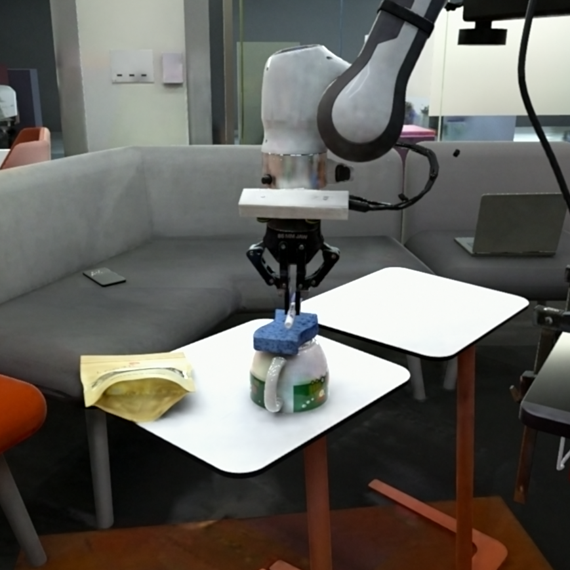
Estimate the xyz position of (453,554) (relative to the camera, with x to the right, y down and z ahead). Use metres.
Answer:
(0.396, 0.634, 1.607)

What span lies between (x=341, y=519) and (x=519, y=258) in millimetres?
1143

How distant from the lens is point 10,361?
1.61m

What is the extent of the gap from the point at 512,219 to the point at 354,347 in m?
0.82

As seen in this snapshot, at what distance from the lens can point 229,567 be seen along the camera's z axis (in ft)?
5.12

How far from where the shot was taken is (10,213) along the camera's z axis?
6.251 ft

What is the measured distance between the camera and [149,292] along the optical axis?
1.98 m

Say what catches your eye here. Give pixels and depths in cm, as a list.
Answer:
- laptop (538,236): 231.4 cm
- table (376,316): 133.3 cm
- yellow bag (147,393): 97.1 cm
- blue sponge (274,337): 94.6 cm
- dark grey slab (103,276): 209.2 cm

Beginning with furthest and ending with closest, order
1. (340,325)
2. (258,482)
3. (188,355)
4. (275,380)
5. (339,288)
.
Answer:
(258,482), (339,288), (340,325), (188,355), (275,380)

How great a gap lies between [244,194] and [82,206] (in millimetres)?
1474

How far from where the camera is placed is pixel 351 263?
226.1 centimetres

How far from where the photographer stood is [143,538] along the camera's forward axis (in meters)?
1.65

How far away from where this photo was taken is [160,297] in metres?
1.94

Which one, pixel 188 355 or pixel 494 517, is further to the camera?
pixel 494 517

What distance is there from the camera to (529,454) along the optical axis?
2.889 feet

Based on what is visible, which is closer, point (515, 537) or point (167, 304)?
point (515, 537)

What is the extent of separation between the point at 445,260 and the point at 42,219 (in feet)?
4.32

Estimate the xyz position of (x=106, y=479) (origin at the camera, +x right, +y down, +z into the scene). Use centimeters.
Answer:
(-43.9, 47.8, 167.7)
